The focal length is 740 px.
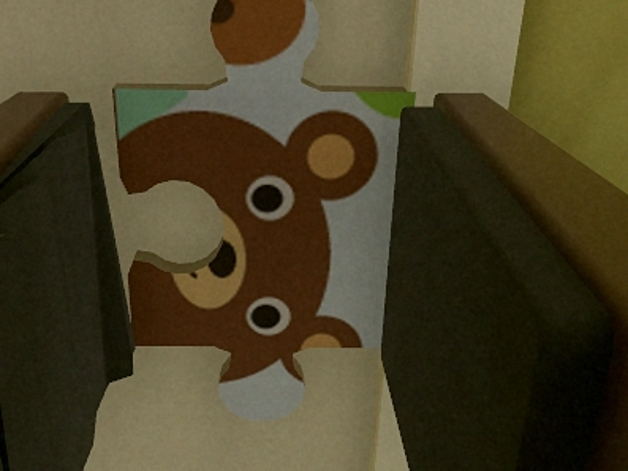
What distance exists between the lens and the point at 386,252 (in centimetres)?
7.9

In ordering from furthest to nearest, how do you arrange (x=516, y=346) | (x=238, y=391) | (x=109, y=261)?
(x=238, y=391) > (x=109, y=261) > (x=516, y=346)

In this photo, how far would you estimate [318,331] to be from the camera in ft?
0.270

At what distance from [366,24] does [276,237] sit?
0.076 feet

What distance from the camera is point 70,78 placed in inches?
2.83

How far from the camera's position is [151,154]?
7.3 cm

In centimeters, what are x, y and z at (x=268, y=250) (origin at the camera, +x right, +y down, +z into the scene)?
(-0.5, 0.2, 7.8)

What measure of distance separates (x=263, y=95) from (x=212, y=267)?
19 millimetres

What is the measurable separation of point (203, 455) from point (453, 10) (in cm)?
6.0

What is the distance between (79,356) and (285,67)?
3.3 cm

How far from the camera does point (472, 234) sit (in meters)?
0.041

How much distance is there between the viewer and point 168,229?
7.9 centimetres

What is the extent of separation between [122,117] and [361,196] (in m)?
0.025

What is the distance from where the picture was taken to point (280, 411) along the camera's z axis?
3.41 inches

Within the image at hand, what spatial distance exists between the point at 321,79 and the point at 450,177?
3.0 cm

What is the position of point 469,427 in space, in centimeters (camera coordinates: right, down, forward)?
(0.9, 1.1, 4.1)

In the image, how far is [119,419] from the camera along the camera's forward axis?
89 mm

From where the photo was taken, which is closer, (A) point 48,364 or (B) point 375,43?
(A) point 48,364

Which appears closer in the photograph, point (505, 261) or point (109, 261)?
point (505, 261)

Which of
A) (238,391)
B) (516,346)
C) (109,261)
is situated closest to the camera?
(516,346)

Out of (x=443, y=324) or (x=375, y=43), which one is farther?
(x=375, y=43)

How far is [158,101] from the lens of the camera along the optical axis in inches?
2.78

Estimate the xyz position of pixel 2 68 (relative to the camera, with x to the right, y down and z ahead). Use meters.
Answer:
(-0.031, -0.016, 0.071)
